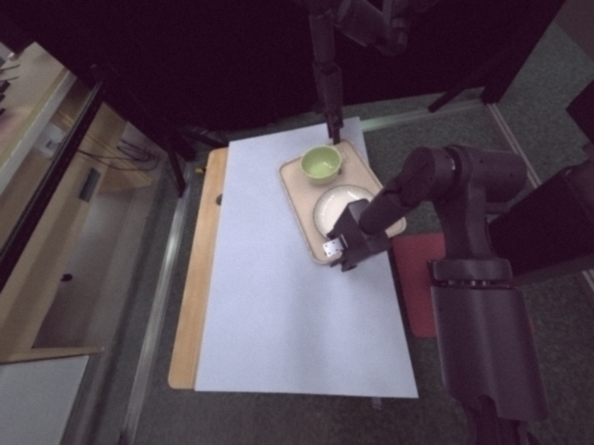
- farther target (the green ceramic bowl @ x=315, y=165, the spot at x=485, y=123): the spot at x=485, y=123
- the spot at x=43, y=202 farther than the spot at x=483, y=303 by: 67.6 centimetres
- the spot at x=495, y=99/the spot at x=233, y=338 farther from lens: the spot at x=495, y=99
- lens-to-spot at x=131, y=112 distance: 138.5 centimetres
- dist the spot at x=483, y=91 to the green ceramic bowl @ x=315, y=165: 140.8 centimetres
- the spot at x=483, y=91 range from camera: 137.3 centimetres
